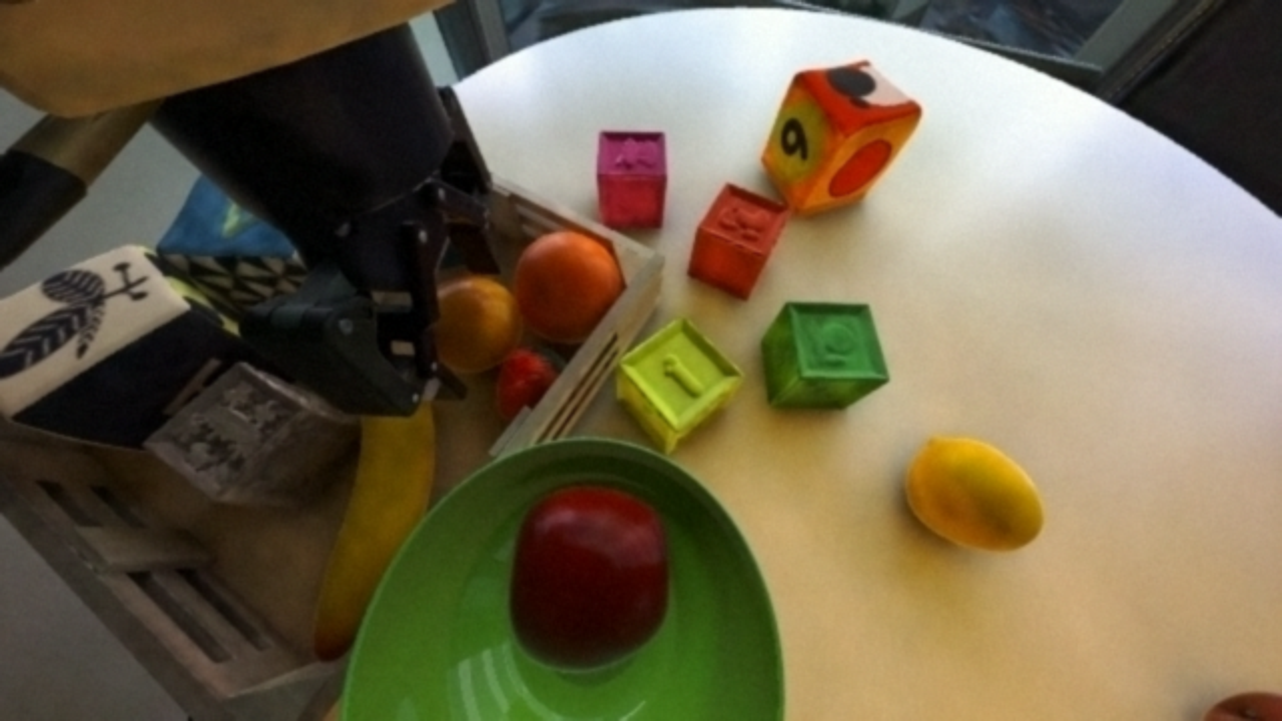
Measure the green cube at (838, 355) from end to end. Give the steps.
Physical span ~ 7.7 cm
Endpoints: (761, 353), (882, 357)
Apparent span = sqrt((882 - 761)**2 + (357 - 353)**2) = 121 px
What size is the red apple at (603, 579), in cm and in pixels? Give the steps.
Physical span ~ 6.7 cm
Endpoints: (508, 579), (668, 579)
Apparent span = 668 - 508 = 160 px
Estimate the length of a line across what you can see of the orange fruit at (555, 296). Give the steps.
Physical span ~ 6.8 cm
Endpoints: (531, 328), (596, 242)
Apparent span = sqrt((596 - 531)**2 + (328 - 242)**2) = 108 px
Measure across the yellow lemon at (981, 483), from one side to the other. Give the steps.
Physical span ~ 5.6 cm
Endpoints: (953, 541), (998, 450)
Apparent span = sqrt((998 - 953)**2 + (541 - 450)**2) = 102 px
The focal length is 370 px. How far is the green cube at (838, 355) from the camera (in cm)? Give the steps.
Distance from the camera = focal length * physical span / apparent span = 370 * 7.7 / 121 = 23.5 cm
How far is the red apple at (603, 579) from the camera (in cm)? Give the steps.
Distance from the camera = focal length * physical span / apparent span = 370 * 6.7 / 160 = 15.5 cm
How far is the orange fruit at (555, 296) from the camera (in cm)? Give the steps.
Distance from the camera = focal length * physical span / apparent span = 370 * 6.8 / 108 = 23.3 cm
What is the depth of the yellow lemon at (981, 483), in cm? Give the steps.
Distance from the camera = focal length * physical span / apparent span = 370 * 5.6 / 102 = 20.3 cm
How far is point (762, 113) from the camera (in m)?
0.41
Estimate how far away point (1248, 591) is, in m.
0.22
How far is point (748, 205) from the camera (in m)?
0.28
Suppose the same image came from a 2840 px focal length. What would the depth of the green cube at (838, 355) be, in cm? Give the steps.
Distance from the camera = focal length * physical span / apparent span = 2840 * 7.7 / 121 = 180.7 cm
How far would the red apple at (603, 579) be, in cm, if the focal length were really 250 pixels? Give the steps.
Distance from the camera = focal length * physical span / apparent span = 250 * 6.7 / 160 = 10.5 cm
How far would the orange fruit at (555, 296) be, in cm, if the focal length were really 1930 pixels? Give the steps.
Distance from the camera = focal length * physical span / apparent span = 1930 * 6.8 / 108 = 121.5 cm
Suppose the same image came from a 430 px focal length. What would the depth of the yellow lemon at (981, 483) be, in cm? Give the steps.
Distance from the camera = focal length * physical span / apparent span = 430 * 5.6 / 102 = 23.6 cm
